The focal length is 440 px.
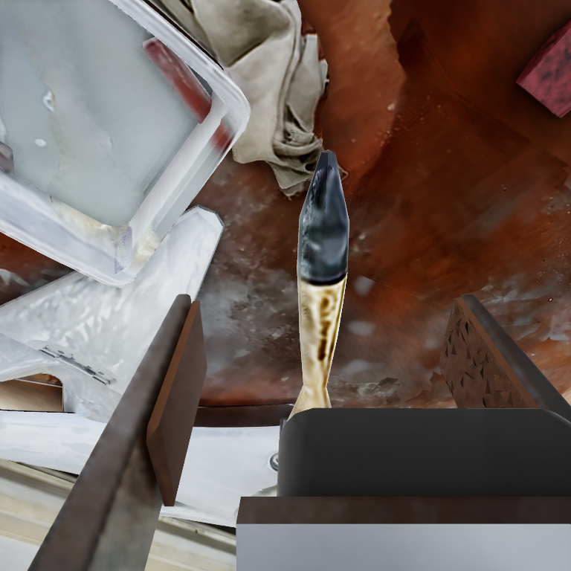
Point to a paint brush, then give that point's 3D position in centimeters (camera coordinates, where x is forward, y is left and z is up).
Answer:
(323, 316), at (15.3, -1.3, -1.1)

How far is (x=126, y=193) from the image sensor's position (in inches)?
12.60

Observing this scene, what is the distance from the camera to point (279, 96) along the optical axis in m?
0.272

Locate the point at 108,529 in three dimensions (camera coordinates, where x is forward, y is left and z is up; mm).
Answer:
(66, 27, -37)

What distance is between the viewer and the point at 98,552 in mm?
62

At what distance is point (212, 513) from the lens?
56.1 cm

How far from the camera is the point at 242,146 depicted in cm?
29.7

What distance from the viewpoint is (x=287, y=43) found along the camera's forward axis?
248 millimetres

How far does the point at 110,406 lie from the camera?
432mm

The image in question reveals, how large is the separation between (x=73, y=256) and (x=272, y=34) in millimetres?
197

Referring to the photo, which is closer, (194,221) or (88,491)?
(88,491)

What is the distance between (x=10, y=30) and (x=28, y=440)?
1.208 ft

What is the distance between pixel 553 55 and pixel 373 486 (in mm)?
330

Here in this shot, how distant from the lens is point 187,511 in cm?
56.8

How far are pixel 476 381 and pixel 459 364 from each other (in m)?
0.010

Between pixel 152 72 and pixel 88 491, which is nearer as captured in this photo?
pixel 88 491

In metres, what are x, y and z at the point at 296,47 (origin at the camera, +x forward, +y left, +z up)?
(0.252, -0.006, 0.137)

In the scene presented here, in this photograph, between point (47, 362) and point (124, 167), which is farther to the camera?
point (47, 362)
